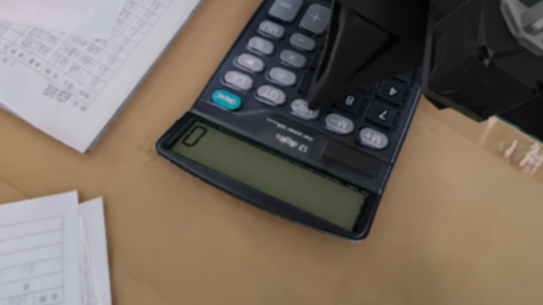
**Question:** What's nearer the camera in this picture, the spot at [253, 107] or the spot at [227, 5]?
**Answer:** The closer one is the spot at [253, 107].

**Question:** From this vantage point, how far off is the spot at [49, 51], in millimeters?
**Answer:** Maybe 287 millimetres.

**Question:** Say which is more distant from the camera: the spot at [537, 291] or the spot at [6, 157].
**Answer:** It's the spot at [6, 157].

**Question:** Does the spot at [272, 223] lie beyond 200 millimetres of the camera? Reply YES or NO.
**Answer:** YES

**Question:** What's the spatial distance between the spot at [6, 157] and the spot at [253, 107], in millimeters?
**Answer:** Roughly 150 millimetres in a straight line.

